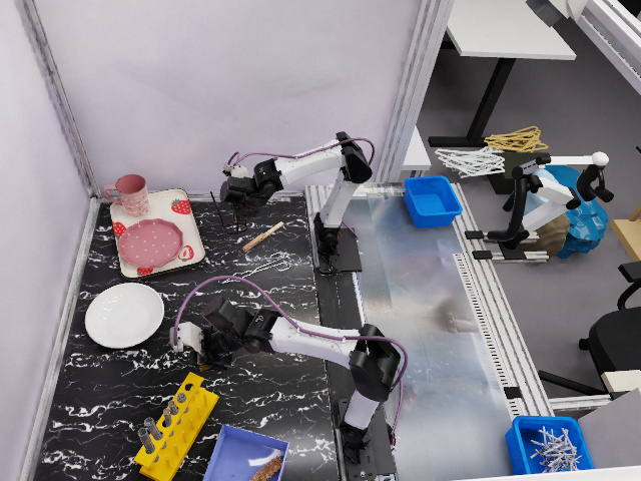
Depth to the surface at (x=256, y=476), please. around 1.13 m
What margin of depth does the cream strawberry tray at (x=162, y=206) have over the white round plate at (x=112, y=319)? around 0.29 m
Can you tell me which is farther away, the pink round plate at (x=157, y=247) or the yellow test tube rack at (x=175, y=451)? the pink round plate
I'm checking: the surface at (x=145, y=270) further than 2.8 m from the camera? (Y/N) N
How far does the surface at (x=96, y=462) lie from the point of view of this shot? around 1.14 m
